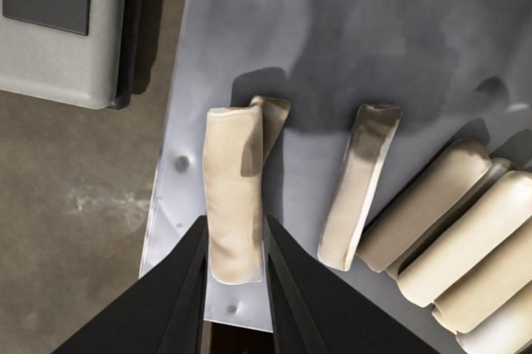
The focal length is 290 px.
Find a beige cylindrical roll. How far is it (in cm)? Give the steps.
Pixel: (235, 239)
Edges: (205, 195), (260, 194)
Apparent size = sqrt((260 - 205)^2 + (195 - 194)^2) = 55 px
Actual size: about 2.8 cm
Distance from the camera = focal length * actual size / apparent size = 290 * 2.8 / 55 = 14.8 cm
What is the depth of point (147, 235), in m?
0.190
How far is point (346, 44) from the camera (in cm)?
15.6
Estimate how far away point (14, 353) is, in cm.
103.1
